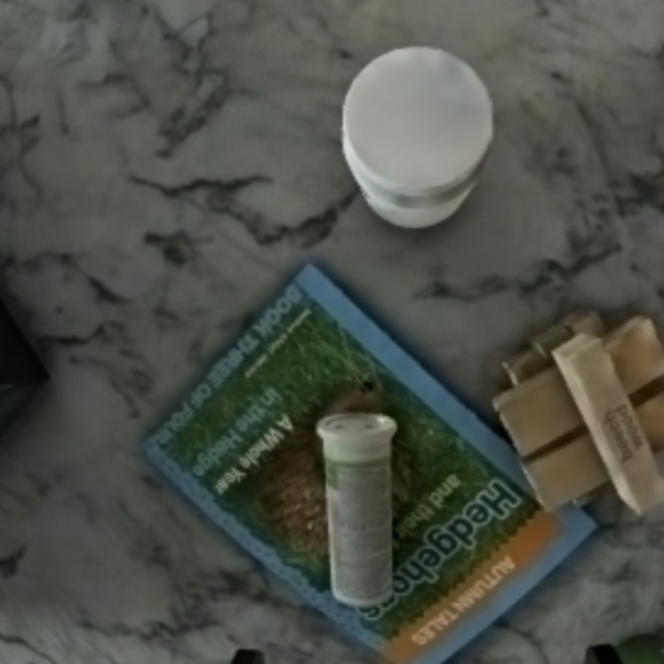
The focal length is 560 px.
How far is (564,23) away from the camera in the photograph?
23.5 centimetres

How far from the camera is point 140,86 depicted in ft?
0.879

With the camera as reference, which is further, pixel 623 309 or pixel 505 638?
pixel 505 638

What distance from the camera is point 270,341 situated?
0.261 m

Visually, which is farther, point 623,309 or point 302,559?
point 302,559

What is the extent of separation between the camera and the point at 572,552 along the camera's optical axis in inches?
10.21

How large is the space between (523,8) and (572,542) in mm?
275

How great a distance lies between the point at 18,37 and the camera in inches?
10.91

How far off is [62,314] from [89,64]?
5.50 inches

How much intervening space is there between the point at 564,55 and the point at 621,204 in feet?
0.268

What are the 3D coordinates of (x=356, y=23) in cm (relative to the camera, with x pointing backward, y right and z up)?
(-25.0, 0.9, 15.4)

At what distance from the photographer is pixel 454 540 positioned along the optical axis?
0.258 metres

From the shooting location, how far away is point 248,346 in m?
0.262

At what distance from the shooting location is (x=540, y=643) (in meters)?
0.266

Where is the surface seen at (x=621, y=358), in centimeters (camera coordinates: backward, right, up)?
(-20.8, 11.8, -1.3)

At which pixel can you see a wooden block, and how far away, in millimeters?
[591, 395], 187 millimeters

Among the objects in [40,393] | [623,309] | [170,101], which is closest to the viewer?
[623,309]

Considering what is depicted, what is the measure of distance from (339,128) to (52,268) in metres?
0.174
